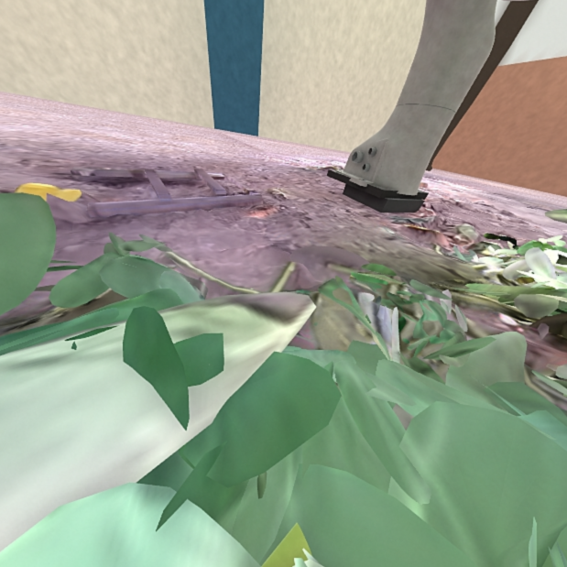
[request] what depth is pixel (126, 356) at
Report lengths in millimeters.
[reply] 55 millimeters
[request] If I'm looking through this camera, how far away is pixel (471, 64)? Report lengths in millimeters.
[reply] 282 millimeters
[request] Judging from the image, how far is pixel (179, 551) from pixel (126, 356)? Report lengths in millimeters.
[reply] 48 millimeters
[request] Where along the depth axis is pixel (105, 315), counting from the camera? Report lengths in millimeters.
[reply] 82 millimeters
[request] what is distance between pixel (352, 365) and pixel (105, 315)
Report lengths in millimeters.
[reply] 123 millimeters
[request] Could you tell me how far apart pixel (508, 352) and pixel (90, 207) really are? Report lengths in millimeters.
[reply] 456 millimeters
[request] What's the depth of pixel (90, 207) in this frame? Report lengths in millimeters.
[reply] 234 millimeters
